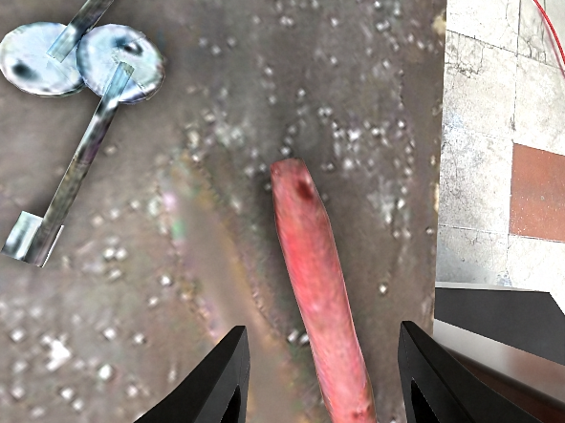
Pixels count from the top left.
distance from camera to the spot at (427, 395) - 8 cm.
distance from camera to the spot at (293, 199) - 14 cm.
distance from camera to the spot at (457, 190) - 117 cm.
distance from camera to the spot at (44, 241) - 13 cm.
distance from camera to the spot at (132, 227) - 14 cm.
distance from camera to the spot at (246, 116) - 16 cm.
